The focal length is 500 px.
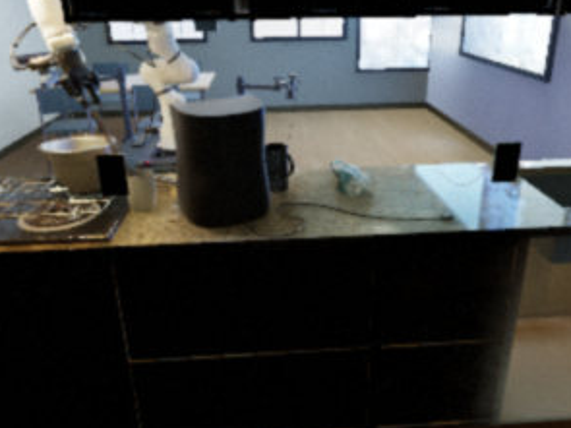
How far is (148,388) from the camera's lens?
5.414 feet

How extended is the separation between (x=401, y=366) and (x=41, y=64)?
1473mm

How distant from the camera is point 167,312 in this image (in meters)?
1.54

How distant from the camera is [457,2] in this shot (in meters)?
1.21

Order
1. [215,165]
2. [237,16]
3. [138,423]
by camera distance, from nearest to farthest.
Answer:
[237,16] < [215,165] < [138,423]

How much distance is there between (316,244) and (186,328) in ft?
1.57

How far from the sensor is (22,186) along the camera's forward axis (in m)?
1.79

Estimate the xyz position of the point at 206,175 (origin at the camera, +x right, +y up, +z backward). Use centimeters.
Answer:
(-22.4, 11.0, -143.5)

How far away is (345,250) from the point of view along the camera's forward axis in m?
1.47

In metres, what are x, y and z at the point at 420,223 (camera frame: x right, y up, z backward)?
(0.409, -0.029, -1.508)

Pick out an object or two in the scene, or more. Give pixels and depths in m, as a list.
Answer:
- deep metal bowl [90, 175]: 1.667 m
- white mug [140, 196]: 1.604 m
- black air fryer [221, 184]: 1.444 m

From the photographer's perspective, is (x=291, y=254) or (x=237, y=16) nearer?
(x=237, y=16)

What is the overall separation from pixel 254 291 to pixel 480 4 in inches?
39.11

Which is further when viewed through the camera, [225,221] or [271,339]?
[271,339]

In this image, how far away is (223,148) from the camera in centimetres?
140.6

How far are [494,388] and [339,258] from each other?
0.75 metres

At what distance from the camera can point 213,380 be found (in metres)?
1.65

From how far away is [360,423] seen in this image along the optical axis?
5.741 feet
